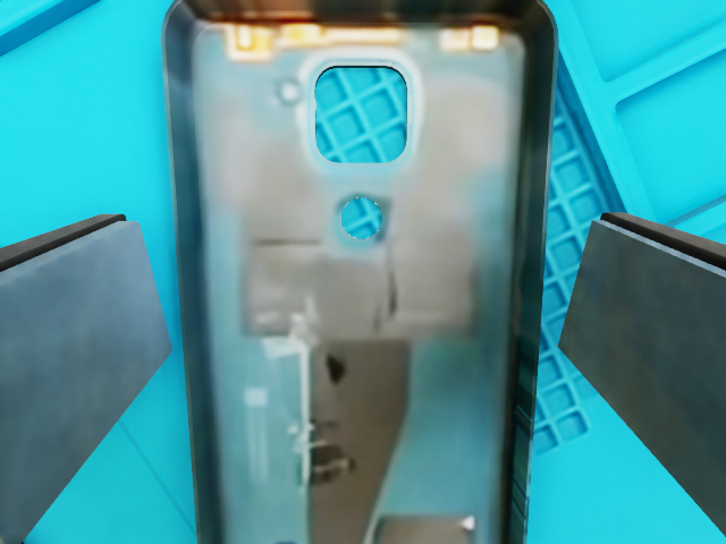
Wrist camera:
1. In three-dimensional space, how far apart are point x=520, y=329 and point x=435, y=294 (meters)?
Between point x=520, y=329 and point x=435, y=294, the distance is 0.021 metres.
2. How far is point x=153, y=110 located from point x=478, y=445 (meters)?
The distance from point x=153, y=110 to point x=478, y=445 is 0.107 metres.
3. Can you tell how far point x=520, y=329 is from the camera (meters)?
From the lens, point x=520, y=329 is about 0.080 metres away.
